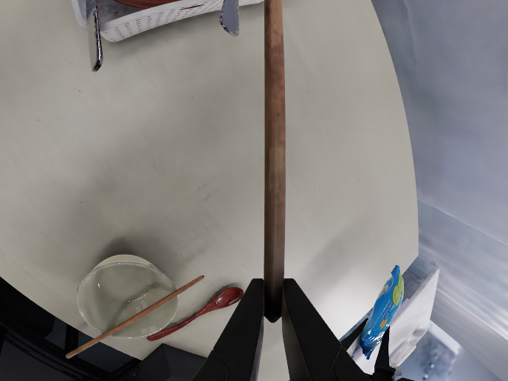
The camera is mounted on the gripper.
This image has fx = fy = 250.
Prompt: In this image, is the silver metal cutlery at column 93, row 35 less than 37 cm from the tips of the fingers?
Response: Yep

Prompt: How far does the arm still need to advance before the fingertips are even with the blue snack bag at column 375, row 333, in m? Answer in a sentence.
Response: Along the gripper's pointing direction, the blue snack bag at column 375, row 333 lies ahead of the fingertips by 0.094 m.

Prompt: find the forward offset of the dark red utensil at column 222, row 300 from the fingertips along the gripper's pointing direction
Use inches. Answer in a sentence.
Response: The fingertips would come level with the dark red utensil at column 222, row 300 after a forward move of 7.7 in.

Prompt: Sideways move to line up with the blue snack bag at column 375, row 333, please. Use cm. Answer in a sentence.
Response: The left-right offset of the blue snack bag at column 375, row 333 with respect to the end effector is 14.7 cm right.

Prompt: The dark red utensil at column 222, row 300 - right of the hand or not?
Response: Nope

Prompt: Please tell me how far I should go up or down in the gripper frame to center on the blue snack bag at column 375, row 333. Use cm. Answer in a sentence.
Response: For the arm to point straight at the blue snack bag at column 375, row 333, its up/down shift in the gripper frame is 20.9 cm down.

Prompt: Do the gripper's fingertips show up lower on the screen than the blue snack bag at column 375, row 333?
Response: Nope.

